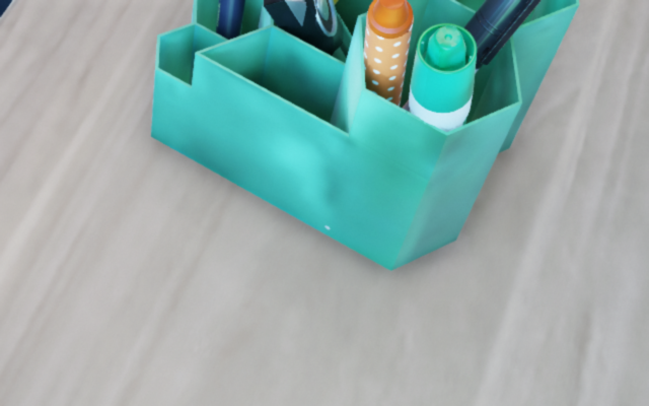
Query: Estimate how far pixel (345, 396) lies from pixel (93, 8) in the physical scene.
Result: approx 189 mm
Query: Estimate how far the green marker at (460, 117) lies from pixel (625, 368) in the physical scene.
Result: approx 128 mm
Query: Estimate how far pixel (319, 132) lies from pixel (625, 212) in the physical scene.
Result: approx 143 mm
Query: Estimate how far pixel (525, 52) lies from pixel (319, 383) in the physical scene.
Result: approx 134 mm
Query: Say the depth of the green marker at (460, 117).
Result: 388 mm or so.
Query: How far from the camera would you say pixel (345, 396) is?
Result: 430 mm or so.
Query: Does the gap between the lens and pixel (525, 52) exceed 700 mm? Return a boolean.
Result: false
